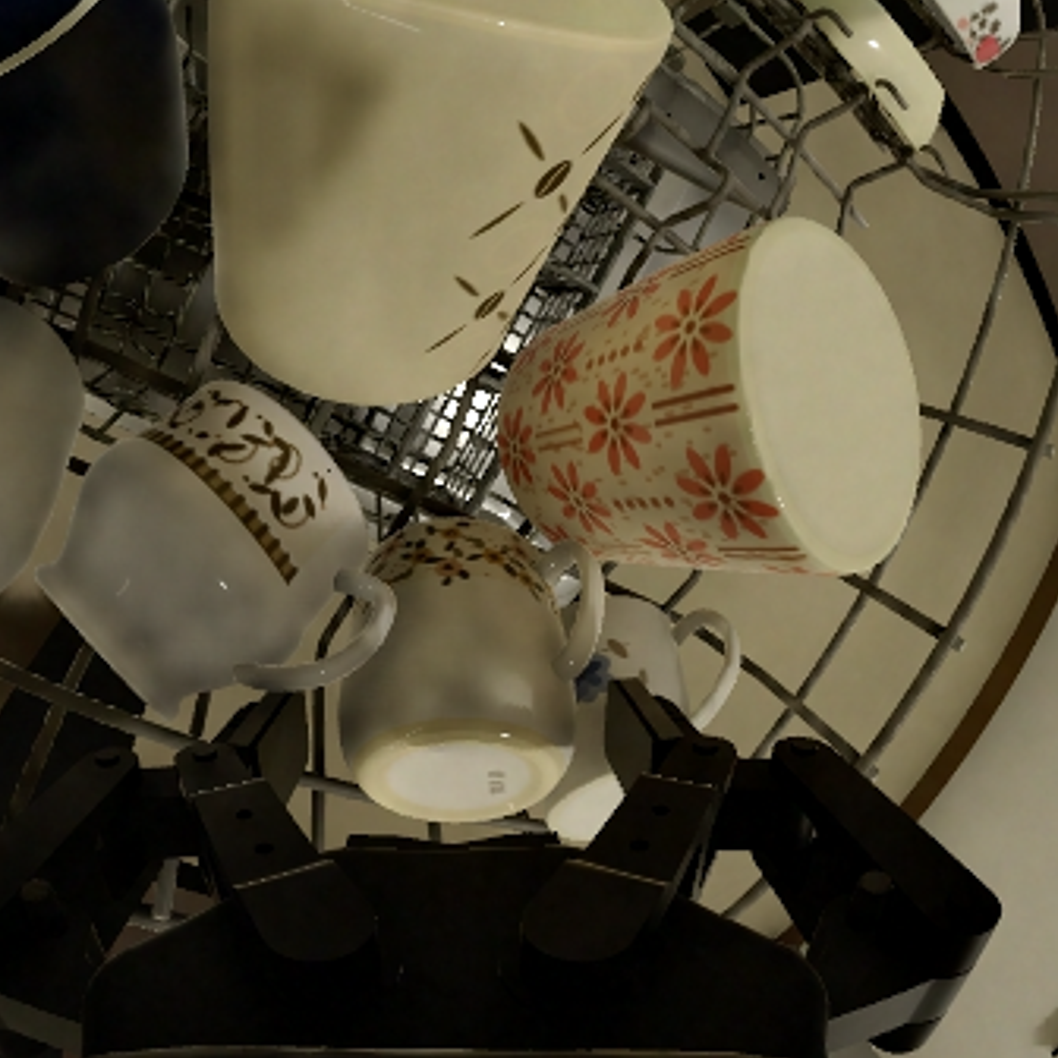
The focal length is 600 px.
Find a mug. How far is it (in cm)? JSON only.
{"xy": [703, 366], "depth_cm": 9.9}
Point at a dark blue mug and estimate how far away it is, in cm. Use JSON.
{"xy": [89, 124], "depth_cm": 7.8}
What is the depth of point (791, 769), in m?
0.09
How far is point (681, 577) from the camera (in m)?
0.86
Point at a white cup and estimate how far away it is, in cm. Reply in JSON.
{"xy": [473, 719], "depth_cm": 12.3}
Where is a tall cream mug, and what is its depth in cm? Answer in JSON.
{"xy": [429, 67], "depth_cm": 5.9}
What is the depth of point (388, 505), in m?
0.53
